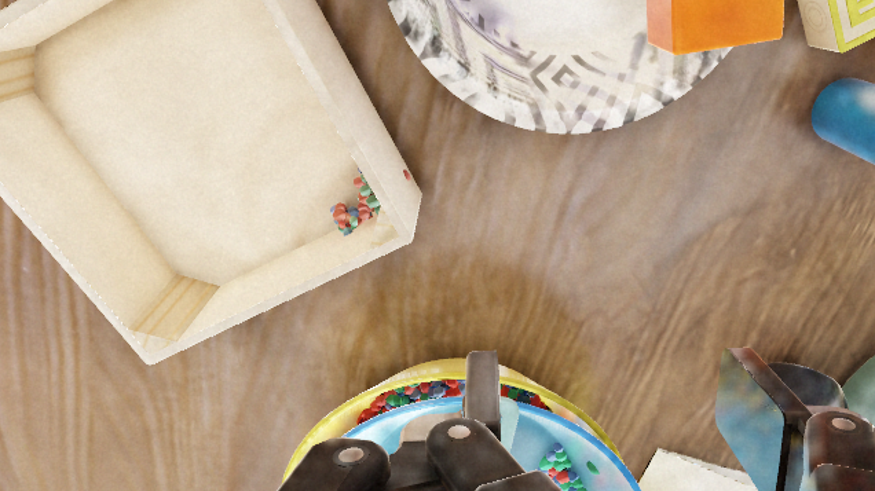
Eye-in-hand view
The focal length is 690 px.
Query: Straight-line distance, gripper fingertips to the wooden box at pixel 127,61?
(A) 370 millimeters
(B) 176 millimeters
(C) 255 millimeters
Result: C
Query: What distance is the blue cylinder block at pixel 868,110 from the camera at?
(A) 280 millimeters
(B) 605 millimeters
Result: A
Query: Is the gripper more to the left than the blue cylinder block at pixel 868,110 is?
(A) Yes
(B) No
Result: A
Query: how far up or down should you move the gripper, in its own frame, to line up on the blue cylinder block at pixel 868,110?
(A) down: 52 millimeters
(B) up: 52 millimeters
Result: B
